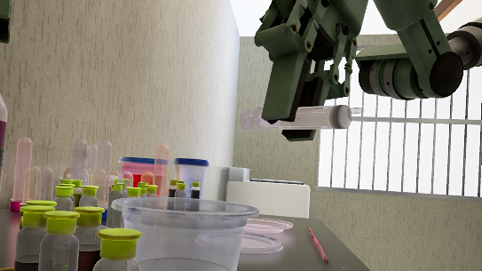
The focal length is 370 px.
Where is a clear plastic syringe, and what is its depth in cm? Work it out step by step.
Position in the image: (322, 115)
Endpoints: (301, 107), (302, 129)
Span in pixels = sqrt((302 - 301)^2 + (129 - 107)^2) = 22 px
Physical span ≈ 1.6 cm
Depth = focal length * physical span / span in pixels = 370 * 1.6 / 22 = 26.9 cm
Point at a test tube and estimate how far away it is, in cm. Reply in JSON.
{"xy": [46, 179], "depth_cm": 51.2}
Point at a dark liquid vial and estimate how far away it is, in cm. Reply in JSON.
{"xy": [112, 268], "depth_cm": 13.2}
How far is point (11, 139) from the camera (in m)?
0.612
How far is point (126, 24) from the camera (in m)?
1.039
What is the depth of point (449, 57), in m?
0.502
